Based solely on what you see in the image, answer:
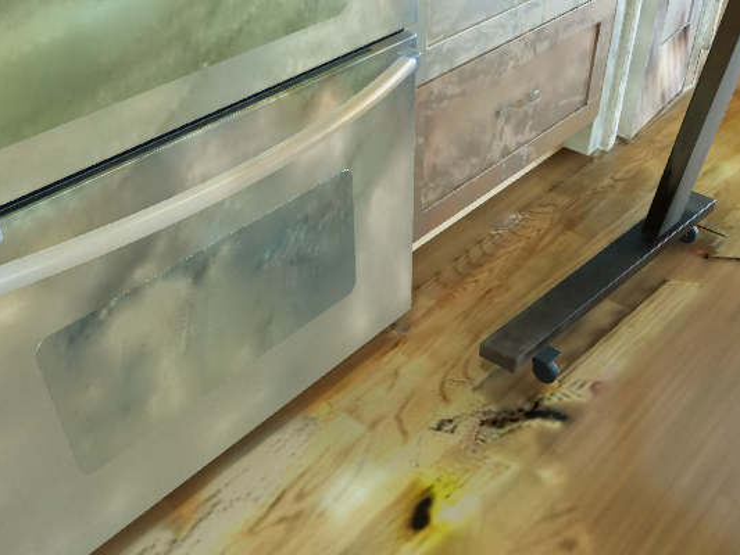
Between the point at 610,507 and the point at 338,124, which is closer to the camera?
the point at 338,124

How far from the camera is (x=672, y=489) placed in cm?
113.3

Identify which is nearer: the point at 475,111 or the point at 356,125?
the point at 356,125

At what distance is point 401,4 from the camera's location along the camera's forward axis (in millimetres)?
1015

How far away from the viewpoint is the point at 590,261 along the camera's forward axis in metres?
1.410

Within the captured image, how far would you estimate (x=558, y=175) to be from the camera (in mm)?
1828

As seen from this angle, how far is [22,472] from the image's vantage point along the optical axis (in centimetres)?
86.1

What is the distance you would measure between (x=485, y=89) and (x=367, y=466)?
2.262 feet

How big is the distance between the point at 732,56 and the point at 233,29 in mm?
828

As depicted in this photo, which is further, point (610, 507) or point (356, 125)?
point (610, 507)

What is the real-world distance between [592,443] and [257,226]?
0.621 m

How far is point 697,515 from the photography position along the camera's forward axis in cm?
109.8

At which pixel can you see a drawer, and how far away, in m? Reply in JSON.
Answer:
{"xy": [461, 153], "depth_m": 1.420}

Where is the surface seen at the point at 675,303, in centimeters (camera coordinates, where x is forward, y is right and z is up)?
(145.9, 57.2, -4.8)

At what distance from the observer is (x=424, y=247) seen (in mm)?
1613

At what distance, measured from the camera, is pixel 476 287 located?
1506mm

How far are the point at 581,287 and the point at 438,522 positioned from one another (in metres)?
0.494

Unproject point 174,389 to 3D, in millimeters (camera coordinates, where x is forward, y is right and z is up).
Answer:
(989, -248, -141)
